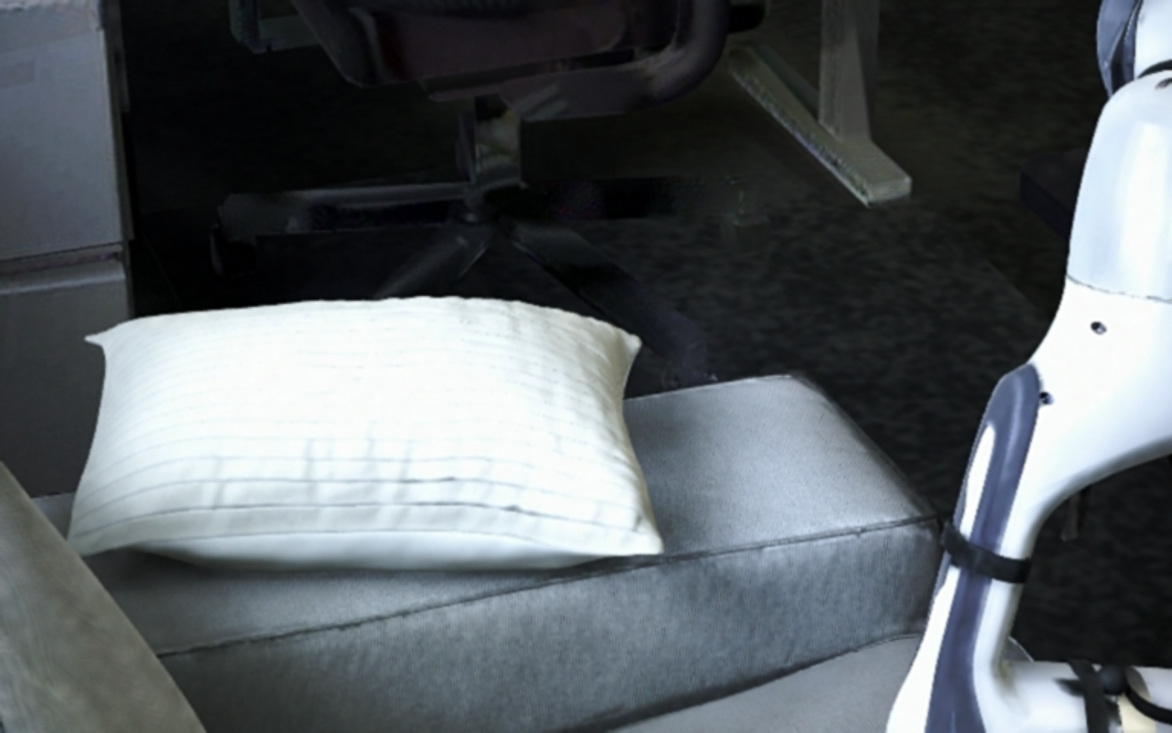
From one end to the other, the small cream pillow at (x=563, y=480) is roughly 0.4 metres.
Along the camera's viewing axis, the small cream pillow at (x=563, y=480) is 2.0 metres out.
